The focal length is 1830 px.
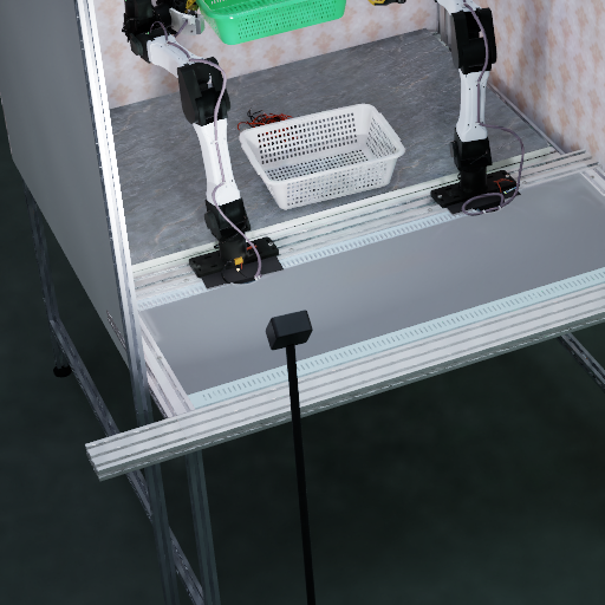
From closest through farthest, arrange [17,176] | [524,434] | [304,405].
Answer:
[304,405]
[524,434]
[17,176]

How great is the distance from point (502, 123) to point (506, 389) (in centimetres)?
78.6

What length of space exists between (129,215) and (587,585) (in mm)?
1401

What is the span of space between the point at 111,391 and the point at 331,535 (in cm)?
85.5

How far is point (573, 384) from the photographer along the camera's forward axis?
496.5 centimetres

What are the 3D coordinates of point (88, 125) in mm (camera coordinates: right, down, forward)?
(-431, -355, 3683)

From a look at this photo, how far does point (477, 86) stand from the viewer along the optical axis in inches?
163.00

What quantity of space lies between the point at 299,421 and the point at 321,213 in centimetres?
89.4

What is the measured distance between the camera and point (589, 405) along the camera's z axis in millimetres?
4889

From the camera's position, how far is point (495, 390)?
496.5 cm

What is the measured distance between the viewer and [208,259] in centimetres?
416.4

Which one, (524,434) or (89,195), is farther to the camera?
(524,434)

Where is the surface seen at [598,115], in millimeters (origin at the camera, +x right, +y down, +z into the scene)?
(703, -445, 4350)

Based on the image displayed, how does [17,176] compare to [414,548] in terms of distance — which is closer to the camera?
[414,548]

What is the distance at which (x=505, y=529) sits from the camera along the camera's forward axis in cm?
453.0

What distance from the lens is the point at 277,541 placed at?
454.6 cm

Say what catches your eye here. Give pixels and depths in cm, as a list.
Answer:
- white plastic basket (369, 111): 448.2 cm

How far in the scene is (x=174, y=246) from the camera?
13.892 ft
